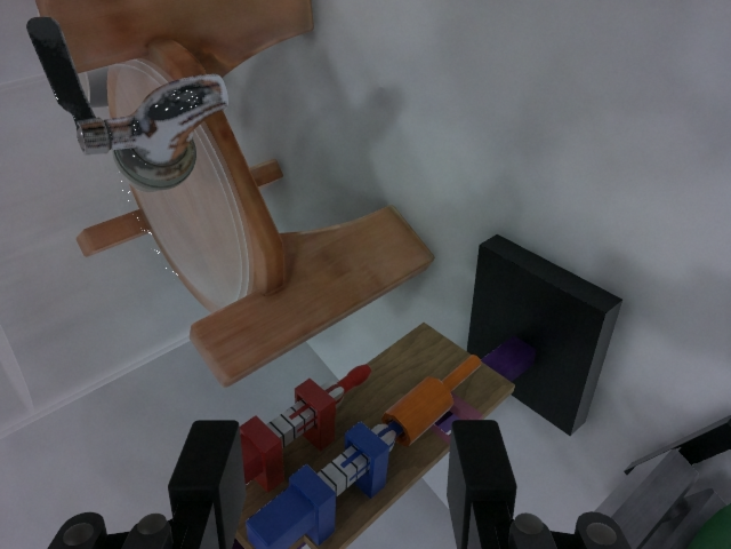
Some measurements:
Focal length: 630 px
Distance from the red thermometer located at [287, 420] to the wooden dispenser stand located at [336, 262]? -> 12.4 cm.
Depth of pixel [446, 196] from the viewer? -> 33.8 cm.
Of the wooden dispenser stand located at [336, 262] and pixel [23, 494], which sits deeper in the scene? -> Pixel [23, 494].
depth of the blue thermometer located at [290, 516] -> 20.3 cm.
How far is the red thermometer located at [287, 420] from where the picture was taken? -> 23.3 cm.
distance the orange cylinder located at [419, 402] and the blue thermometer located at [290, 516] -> 6.4 cm.
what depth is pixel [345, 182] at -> 40.4 cm.
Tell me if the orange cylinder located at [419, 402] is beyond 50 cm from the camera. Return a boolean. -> False
